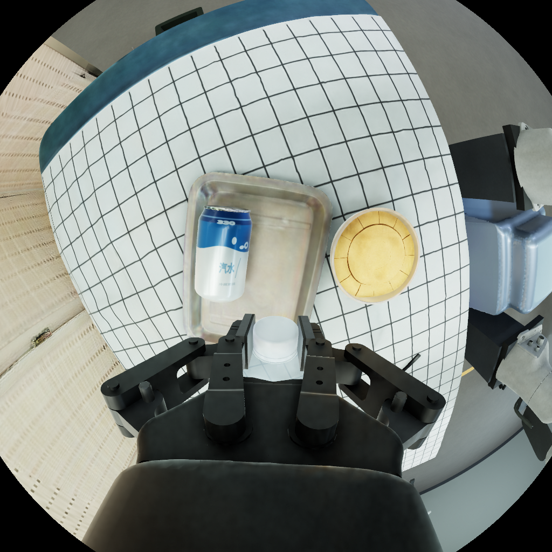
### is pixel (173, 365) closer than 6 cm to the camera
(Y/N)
N.

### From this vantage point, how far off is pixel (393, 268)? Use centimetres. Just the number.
25.6

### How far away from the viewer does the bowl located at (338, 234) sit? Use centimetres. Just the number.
23.6

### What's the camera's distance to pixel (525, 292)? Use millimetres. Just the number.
293

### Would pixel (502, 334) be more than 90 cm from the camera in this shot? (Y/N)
N.

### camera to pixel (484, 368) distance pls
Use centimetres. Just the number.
42.2

